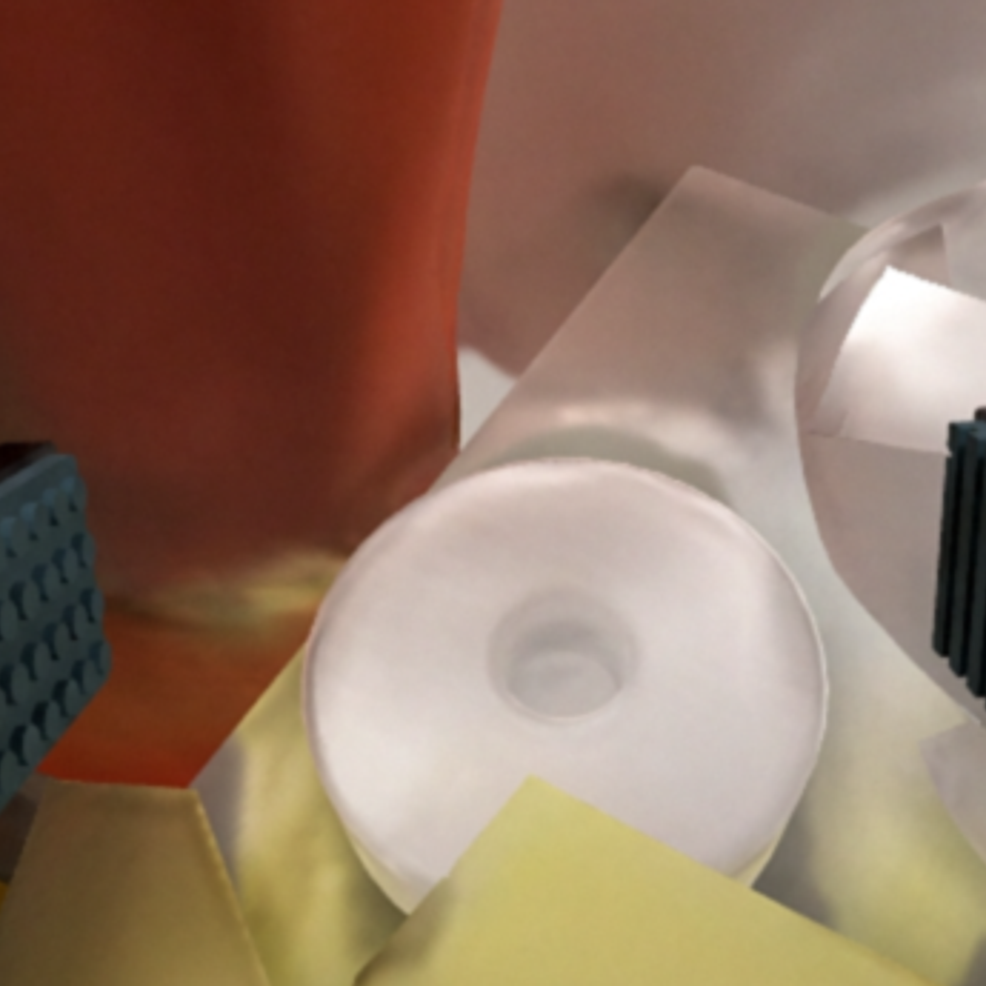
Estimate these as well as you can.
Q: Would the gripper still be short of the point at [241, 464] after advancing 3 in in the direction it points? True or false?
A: False.
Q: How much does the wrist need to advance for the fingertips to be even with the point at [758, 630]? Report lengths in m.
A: 0.013 m more.
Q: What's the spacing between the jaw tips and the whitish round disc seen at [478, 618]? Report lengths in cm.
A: approx 2.3 cm
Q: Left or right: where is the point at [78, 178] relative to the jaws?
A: Left!
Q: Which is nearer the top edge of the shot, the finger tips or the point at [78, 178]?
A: The point at [78, 178] is closer to the top edge than the finger tips.
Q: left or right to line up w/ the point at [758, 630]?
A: Hmm, right.
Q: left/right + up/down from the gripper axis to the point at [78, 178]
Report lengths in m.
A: It's 0.044 m left and 0.033 m up in the gripper's frame.
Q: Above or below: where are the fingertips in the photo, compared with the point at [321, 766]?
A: The fingertips appear above the point at [321, 766] in the photo.
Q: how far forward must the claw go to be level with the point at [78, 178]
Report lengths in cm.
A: 1.0 cm along the approach axis.
